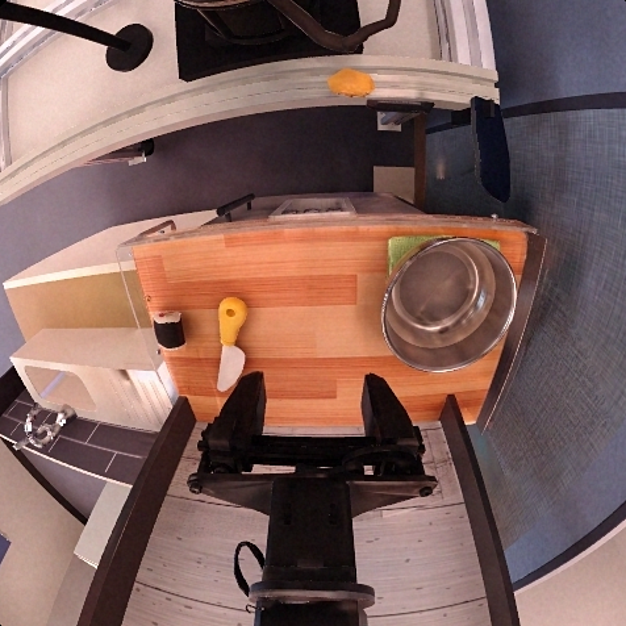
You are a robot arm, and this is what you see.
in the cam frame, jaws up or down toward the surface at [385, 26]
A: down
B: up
B
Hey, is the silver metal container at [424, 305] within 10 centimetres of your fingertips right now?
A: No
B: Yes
A
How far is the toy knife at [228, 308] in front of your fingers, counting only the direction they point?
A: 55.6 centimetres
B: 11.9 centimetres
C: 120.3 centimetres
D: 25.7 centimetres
B
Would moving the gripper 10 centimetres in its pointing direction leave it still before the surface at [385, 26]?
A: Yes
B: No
B
